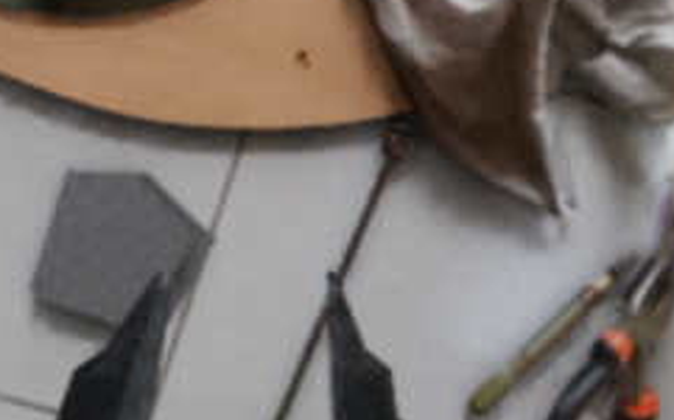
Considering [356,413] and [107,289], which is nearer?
[356,413]

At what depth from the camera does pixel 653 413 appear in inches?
13.62

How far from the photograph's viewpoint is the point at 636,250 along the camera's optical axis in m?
0.347

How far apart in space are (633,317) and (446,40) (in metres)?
0.226

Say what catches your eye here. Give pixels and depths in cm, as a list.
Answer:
- black orange pliers [613, 345]: 34.0 cm

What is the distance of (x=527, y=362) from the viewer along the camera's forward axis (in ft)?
1.089

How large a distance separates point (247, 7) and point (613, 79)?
23.8 centimetres

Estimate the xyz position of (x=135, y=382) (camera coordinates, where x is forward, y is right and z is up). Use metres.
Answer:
(0.103, -0.045, -0.038)

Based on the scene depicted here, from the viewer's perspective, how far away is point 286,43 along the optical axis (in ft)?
0.998

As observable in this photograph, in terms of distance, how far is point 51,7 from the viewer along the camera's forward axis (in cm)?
27.5

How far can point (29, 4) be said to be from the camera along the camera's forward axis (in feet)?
0.895

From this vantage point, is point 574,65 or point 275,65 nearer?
point 275,65

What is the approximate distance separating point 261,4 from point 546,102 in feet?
0.608

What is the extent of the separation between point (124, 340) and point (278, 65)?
0.229 metres

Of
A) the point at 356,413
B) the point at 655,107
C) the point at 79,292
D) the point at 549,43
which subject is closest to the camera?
the point at 356,413

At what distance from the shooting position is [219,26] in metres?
0.296

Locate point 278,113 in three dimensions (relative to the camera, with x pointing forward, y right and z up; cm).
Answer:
(30.4, -3.9, 5.9)

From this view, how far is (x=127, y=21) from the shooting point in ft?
0.939
